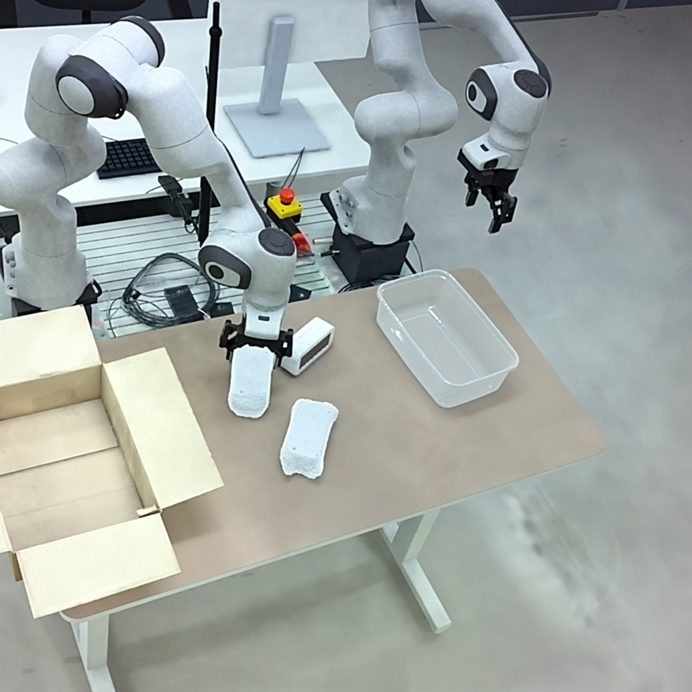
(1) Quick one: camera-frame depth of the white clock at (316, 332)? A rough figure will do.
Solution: ~2.1 m
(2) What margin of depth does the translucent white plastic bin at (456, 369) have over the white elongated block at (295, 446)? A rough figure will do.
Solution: ~0.3 m
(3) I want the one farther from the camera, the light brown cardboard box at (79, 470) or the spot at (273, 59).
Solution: The spot at (273, 59)
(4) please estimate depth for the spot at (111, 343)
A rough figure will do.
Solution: ~2.1 m
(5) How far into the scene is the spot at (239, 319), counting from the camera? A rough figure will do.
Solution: ~2.2 m
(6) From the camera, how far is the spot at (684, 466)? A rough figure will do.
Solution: ~3.4 m
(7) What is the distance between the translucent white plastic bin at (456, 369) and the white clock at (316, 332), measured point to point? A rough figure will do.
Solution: ~0.3 m
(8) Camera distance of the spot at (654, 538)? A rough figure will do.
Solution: ~3.1 m
